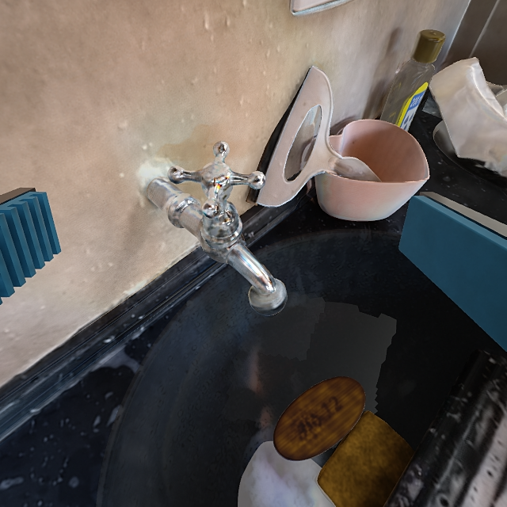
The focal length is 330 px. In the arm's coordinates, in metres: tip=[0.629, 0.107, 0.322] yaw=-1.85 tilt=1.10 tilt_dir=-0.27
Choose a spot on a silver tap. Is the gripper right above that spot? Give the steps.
Silver tap: at (273, 299)
Spot straight below the gripper: (245, 440)
Error right in the picture: about 0.020 m
Error up in the picture: about 0.040 m
Picture right, in the arm's axes = (cos(yaw), sin(yaw)) = (cos(-1.85), sin(-1.85)) = (-0.276, -0.961)
Picture up, in the arm's axes = (-sin(yaw), cos(yaw)) = (0.961, -0.276)
Move = error right * picture right + error up * picture up = 0.020 * (-0.276, -0.961) + 0.040 * (0.961, -0.276) = (0.033, -0.030) m
New position = tip + move = (0.629, 0.107) + (0.033, -0.030) = (0.662, 0.077) m
Length of the move = sqrt(0.033^2 + (-0.030)^2) = 0.045 m
Lined up (within 0.02 m)? 0.045 >= 0.02, so no
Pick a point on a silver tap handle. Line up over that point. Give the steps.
Silver tap handle: at (211, 181)
Spot straight below the gripper: (245, 440)
Error right in the picture: about -0.014 m
Error up in the picture: about 0.066 m
Picture right, in the arm's axes = (cos(yaw), sin(yaw)) = (cos(-1.85), sin(-1.85)) = (-0.276, -0.961)
Picture up, in the arm's axes = (-sin(yaw), cos(yaw)) = (0.961, -0.276)
Move = error right * picture right + error up * picture up = -0.014 * (-0.276, -0.961) + 0.066 * (0.961, -0.276) = (0.067, -0.005) m
New position = tip + move = (0.629, 0.107) + (0.067, -0.005) = (0.696, 0.102) m
Length of the move = sqrt(0.067^2 + (-0.005)^2) = 0.067 m
Lined up already (within 0.02 m)? 0.067 >= 0.02, so no
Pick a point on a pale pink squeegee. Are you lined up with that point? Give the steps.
Pale pink squeegee: at (317, 81)
Spot straight below the gripper: (245, 440)
Error right in the picture: about 0.073 m
Error up in the picture: about 0.248 m
Picture right, in the arm's axes = (cos(yaw), sin(yaw)) = (cos(-1.85), sin(-1.85)) = (-0.276, -0.961)
Picture up, in the arm's axes = (-sin(yaw), cos(yaw)) = (0.961, -0.276)
Move = error right * picture right + error up * picture up = 0.073 * (-0.276, -0.961) + 0.248 * (0.961, -0.276) = (0.218, -0.139) m
New position = tip + move = (0.629, 0.107) + (0.218, -0.139) = (0.847, -0.032) m
Length of the move = sqrt(0.218^2 + (-0.139)^2) = 0.259 m
Lined up (within 0.02 m)? 0.259 >= 0.02, so no
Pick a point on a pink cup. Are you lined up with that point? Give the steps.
Pink cup: at (402, 154)
Spot straight below the gripper: (245, 440)
Error right in the picture: about 0.197 m
Error up in the picture: about 0.270 m
Picture right, in the arm's axes = (cos(yaw), sin(yaw)) = (cos(-1.85), sin(-1.85)) = (-0.276, -0.961)
Picture up, in the arm's axes = (-sin(yaw), cos(yaw)) = (0.961, -0.276)
Move = error right * picture right + error up * picture up = 0.197 * (-0.276, -0.961) + 0.270 * (0.961, -0.276) = (0.205, -0.264) m
New position = tip + move = (0.629, 0.107) + (0.205, -0.264) = (0.834, -0.157) m
Length of the move = sqrt(0.205^2 + (-0.264)^2) = 0.334 m
Lined up (within 0.02 m)? 0.334 >= 0.02, so no
